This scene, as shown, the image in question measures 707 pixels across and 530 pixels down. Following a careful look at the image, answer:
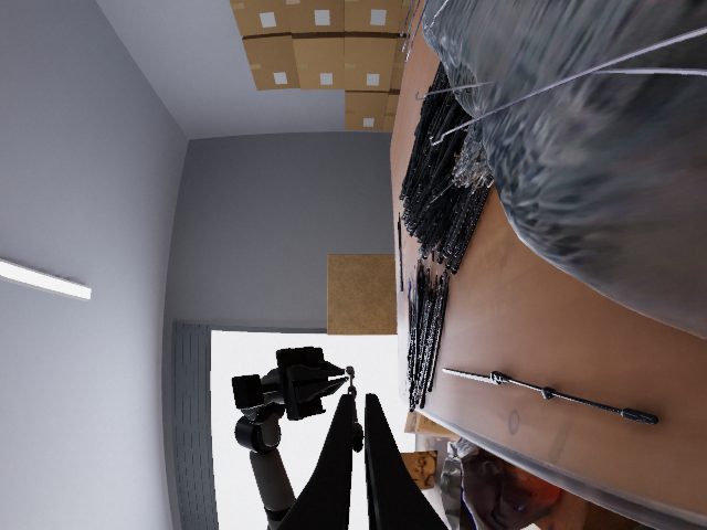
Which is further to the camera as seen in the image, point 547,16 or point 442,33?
point 442,33

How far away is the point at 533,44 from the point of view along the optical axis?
0.070 metres

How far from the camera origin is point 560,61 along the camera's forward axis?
0.204ft

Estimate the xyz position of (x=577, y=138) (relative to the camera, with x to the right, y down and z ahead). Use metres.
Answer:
(0.049, -0.028, 0.063)

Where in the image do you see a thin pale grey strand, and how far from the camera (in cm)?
[693, 70], 3.1 cm

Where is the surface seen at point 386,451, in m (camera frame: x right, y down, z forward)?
(0.008, 0.044, 0.076)

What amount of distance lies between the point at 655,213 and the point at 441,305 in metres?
0.400

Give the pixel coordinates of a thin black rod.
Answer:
[435, 190]

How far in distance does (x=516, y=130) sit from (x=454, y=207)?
287 millimetres

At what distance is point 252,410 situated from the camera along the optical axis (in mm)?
495

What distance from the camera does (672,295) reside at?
0.061 metres

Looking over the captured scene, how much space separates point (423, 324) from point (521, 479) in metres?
0.382

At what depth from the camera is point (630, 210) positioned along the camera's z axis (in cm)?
6.0

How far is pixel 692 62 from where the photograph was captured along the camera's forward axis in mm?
34

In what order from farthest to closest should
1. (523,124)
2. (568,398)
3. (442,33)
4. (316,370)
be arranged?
(316,370), (568,398), (442,33), (523,124)

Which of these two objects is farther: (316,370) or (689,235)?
(316,370)

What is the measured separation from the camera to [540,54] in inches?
2.69

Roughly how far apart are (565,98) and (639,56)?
22 millimetres

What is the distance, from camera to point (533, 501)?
53.2 centimetres
